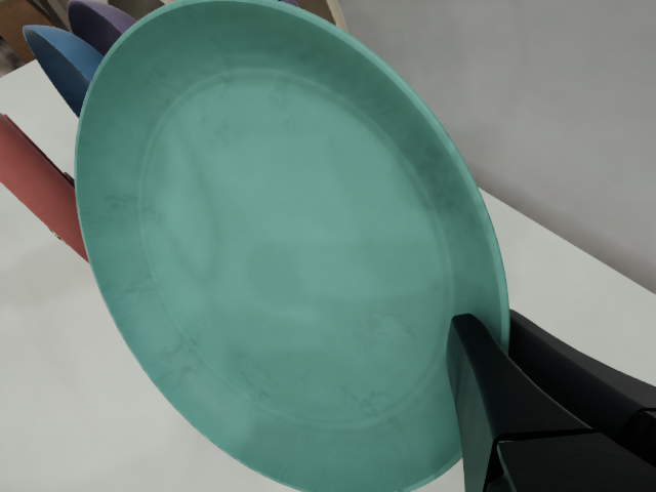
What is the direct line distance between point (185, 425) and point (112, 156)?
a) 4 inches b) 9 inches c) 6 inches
b
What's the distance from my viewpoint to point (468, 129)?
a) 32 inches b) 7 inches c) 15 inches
c
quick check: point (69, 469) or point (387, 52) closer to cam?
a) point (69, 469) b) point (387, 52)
a
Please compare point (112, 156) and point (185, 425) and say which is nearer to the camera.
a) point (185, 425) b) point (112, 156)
b
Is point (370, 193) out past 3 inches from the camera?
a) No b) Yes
b
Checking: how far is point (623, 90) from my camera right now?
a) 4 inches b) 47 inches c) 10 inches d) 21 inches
c
